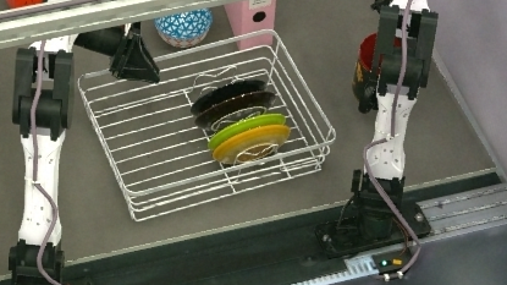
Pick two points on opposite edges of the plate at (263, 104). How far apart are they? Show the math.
Actual size ≈ 15.8 cm
Edge pixels: (196, 125), (276, 95)
Apparent size = √((276 - 196)² + (125 - 95)²) = 85 px
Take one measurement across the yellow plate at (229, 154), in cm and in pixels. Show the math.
Actual size ≈ 14.7 cm
Edge pixels: (215, 159), (290, 129)
Apparent size = √((290 - 215)² + (159 - 129)²) = 81 px
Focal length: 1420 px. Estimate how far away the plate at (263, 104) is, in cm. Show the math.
Distance = focal length × actual size / apparent size = 1420 × 15.8 / 85 = 264.0 cm
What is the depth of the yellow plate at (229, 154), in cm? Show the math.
Distance = focal length × actual size / apparent size = 1420 × 14.7 / 81 = 257.7 cm
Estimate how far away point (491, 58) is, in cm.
267.9
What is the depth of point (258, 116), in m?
2.532
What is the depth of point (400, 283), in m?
2.467
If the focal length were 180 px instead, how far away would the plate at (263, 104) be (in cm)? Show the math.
Distance = focal length × actual size / apparent size = 180 × 15.8 / 85 = 33.5 cm
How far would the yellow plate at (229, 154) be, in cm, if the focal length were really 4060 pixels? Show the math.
Distance = focal length × actual size / apparent size = 4060 × 14.7 / 81 = 736.8 cm
